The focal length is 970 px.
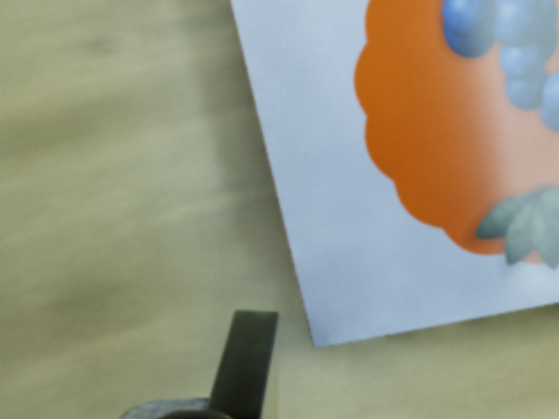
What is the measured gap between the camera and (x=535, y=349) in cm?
18.1

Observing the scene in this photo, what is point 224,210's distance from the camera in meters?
0.169

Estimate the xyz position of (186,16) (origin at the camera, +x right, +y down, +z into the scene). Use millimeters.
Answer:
(-15, -31, 160)

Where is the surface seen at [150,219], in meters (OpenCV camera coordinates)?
(-0.022, 0.002, 0.168)

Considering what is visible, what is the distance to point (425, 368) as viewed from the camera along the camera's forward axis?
180 millimetres

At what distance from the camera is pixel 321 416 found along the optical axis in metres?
0.181

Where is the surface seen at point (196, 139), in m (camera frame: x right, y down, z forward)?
(-0.014, -0.011, 0.165)

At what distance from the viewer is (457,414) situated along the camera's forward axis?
0.601 ft

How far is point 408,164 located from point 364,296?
0.92 inches

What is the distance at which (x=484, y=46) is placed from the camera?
5.74 inches

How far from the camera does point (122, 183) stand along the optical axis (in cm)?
16.6

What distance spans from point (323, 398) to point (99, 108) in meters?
0.066

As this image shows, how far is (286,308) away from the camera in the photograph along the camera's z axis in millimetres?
174

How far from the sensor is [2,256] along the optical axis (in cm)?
16.7
